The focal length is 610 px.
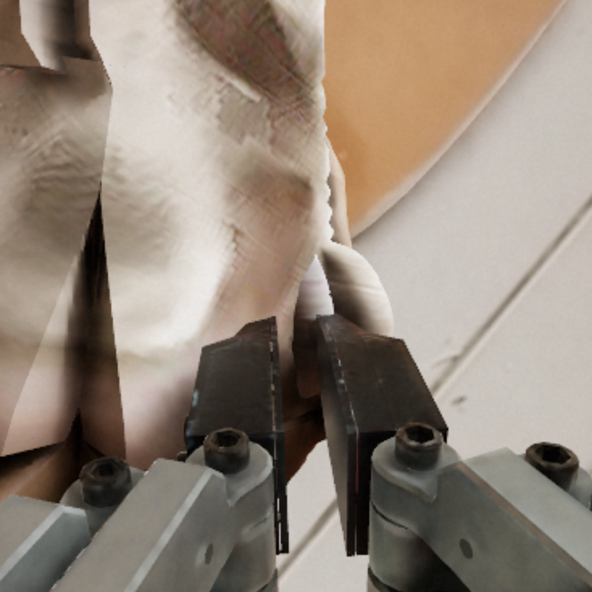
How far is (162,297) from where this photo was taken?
0.099m

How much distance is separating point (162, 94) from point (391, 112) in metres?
0.113

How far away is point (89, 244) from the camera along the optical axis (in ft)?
0.325

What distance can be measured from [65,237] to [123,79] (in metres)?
0.025

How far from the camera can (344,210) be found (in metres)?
0.155

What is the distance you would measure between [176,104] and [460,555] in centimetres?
7.7

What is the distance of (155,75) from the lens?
95 millimetres

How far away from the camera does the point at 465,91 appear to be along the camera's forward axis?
0.205 m

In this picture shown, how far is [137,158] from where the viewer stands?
0.312 ft

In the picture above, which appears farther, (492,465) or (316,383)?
(316,383)

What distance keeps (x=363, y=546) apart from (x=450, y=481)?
0.100 feet

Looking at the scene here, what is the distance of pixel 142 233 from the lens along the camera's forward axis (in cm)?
9.7

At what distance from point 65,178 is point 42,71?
1.8 centimetres

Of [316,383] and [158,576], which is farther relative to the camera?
[316,383]

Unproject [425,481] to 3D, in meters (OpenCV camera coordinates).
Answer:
(0.013, 0.020, 0.063)

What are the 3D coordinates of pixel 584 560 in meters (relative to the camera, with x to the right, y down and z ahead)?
(0.021, 0.019, 0.044)

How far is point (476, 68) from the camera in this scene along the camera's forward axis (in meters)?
0.205

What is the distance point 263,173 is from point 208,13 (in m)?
0.027

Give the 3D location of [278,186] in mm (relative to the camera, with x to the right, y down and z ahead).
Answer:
(-4, -21, 116)

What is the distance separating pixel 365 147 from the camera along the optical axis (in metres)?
0.193
